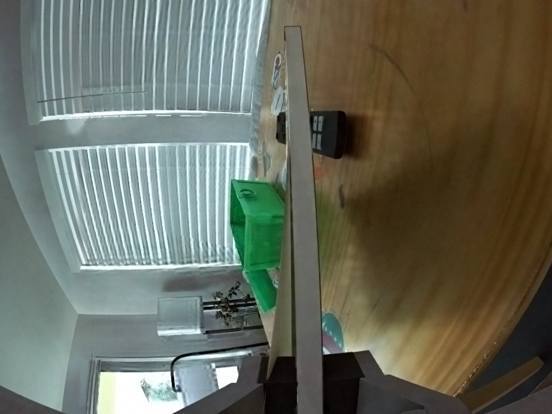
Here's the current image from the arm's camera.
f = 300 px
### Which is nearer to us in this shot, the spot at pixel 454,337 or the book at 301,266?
book at 301,266

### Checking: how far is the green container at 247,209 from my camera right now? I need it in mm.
351

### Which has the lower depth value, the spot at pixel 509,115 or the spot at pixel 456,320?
spot at pixel 509,115

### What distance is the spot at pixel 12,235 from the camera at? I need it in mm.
1279

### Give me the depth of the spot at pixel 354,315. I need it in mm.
219

